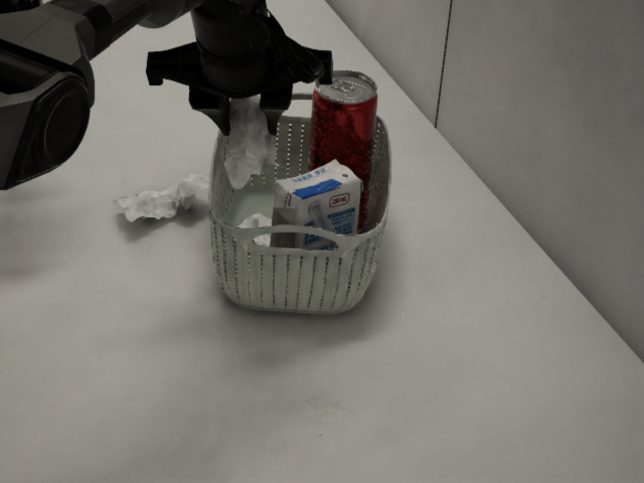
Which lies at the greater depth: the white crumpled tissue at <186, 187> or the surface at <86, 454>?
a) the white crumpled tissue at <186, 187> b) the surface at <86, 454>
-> a)
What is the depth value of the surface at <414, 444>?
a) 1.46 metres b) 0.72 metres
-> a)
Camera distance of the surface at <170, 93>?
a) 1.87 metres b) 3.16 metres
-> a)
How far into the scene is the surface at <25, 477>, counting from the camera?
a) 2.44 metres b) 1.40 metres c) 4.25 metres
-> b)
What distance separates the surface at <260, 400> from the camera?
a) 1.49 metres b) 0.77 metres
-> a)
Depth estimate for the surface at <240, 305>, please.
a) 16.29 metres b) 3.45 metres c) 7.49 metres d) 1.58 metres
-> d)
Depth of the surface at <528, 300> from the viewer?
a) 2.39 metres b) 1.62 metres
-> b)
